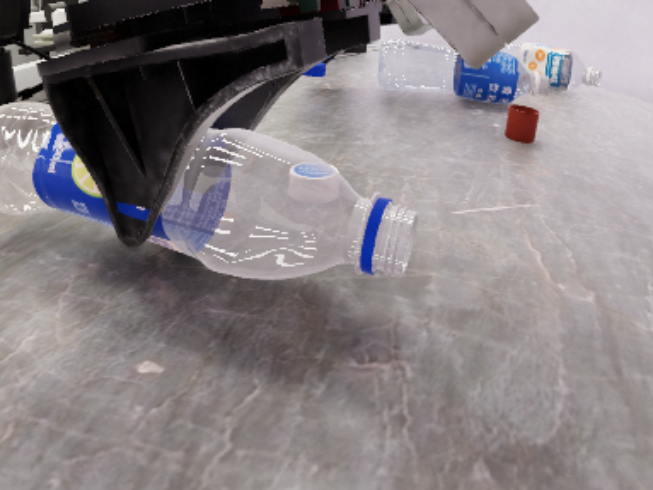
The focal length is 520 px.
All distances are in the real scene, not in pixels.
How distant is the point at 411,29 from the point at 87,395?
1.397ft

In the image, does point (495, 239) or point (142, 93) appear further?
point (495, 239)

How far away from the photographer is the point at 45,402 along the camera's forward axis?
155 mm

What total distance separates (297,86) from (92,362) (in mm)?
497

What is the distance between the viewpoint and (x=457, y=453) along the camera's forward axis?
15.0cm

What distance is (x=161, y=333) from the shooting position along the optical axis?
0.194 meters

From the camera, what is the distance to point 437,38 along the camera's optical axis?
1.075 m

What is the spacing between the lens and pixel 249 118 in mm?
222

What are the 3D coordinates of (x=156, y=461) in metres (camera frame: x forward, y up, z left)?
(0.140, -0.065, 0.051)

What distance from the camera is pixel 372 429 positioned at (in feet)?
0.517

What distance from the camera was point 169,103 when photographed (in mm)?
167

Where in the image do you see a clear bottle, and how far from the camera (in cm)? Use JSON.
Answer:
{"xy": [304, 217], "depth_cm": 18.5}

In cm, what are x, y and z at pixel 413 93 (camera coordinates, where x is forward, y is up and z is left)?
(60.8, 18.5, -10.7)

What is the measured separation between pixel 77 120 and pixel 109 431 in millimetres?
113

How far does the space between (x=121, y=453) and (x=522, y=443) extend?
0.421ft

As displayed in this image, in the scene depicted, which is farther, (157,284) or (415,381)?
(157,284)

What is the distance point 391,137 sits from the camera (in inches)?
17.08

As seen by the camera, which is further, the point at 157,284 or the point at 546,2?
the point at 546,2
